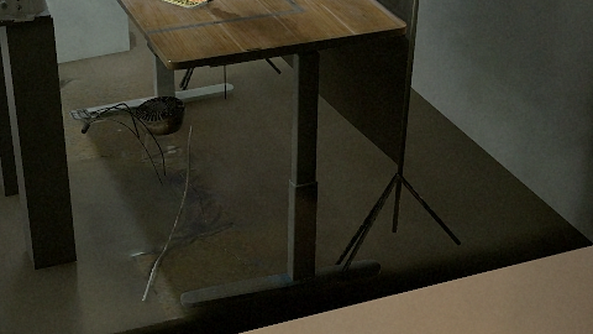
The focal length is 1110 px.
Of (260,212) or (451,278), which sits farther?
(260,212)

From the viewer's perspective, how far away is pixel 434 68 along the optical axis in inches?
185.13

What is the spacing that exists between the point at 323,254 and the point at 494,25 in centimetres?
114.2

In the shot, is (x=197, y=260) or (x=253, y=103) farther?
(x=253, y=103)

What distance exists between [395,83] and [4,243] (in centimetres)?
144.5

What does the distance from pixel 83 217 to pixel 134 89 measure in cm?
104.0

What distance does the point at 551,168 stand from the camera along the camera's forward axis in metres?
4.020

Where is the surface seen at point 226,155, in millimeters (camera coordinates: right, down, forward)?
(-274, -46, 4363)

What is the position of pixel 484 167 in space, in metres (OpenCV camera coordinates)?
(0.732, 0.002, 4.314)

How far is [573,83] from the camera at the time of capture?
380.1 cm

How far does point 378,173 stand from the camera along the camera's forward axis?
425.8 centimetres

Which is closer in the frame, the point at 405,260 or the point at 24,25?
the point at 24,25

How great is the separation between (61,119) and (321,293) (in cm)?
99.2

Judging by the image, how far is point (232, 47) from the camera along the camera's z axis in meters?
3.112

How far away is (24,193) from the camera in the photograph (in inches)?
139.92

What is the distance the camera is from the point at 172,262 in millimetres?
3717

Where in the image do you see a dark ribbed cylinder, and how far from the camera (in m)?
(155, 113), 4.479 m

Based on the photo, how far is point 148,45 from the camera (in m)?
3.189
